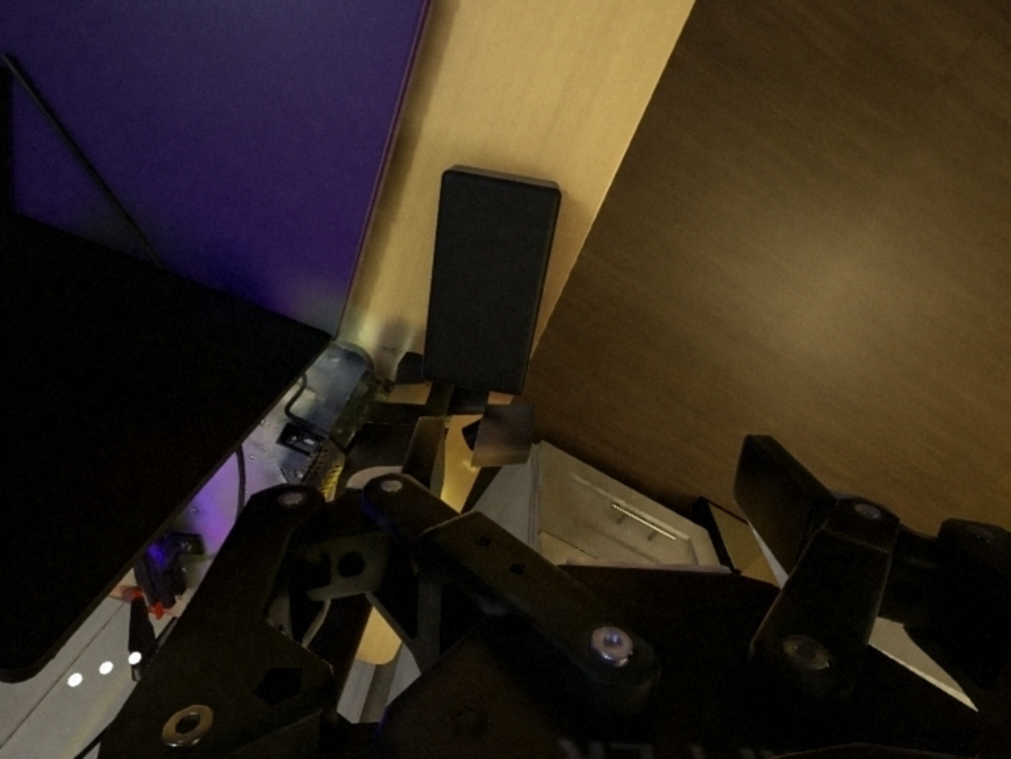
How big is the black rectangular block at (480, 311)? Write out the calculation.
Real size ≈ 14.5 cm
Edge pixels: (468, 387), (504, 172)
Apparent size = √((504 - 468)² + (387 - 172)²) = 218 px
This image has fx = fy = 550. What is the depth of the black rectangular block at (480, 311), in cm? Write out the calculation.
Distance from the camera = focal length × real size / apparent size = 550 × 14.5 / 218 = 36.6 cm
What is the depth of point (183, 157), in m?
0.36
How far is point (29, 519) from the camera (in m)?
0.20
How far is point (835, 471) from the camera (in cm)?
130.5
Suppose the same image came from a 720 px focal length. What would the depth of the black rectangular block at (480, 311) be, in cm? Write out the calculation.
Distance from the camera = focal length × real size / apparent size = 720 × 14.5 / 218 = 47.9 cm
